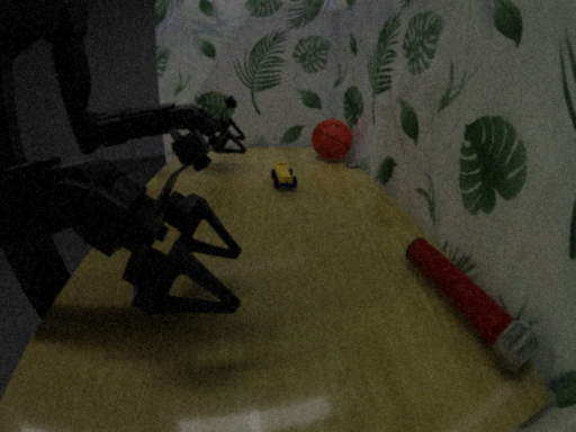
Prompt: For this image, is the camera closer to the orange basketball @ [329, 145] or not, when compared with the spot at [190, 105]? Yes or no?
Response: No

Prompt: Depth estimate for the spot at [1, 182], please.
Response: Roughly 0.165 m

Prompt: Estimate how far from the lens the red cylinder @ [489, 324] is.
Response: Roughly 0.220 m

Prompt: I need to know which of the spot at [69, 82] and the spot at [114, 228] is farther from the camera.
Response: The spot at [69, 82]

